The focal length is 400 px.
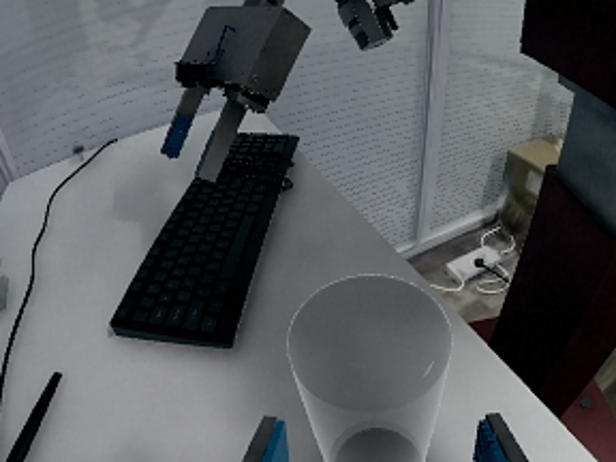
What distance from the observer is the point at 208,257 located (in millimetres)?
454

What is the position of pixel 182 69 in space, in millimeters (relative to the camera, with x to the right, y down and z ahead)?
(-125, -154, 356)

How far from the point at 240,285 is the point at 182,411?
149mm

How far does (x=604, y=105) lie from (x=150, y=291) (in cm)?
47.6

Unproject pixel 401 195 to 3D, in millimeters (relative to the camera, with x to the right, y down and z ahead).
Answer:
(317, -122, 1343)

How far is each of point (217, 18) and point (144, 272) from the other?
292 mm

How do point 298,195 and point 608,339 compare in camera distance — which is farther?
point 298,195

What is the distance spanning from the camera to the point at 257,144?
26.21 inches

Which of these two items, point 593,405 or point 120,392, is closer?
point 120,392

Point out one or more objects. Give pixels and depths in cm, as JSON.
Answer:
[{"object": "power strip", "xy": [452, 268], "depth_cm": 140.2}, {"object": "black computer keyboard", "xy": [189, 287], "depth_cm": 41.4}]

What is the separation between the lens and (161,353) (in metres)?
0.373

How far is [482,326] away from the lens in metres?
0.851

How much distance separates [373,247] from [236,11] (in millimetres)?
306

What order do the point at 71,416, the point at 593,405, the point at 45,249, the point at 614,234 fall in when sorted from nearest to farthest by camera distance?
1. the point at 614,234
2. the point at 71,416
3. the point at 45,249
4. the point at 593,405

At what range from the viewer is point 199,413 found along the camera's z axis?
0.319 metres

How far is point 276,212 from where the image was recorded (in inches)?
21.23

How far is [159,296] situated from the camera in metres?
0.409

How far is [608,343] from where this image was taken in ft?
1.302
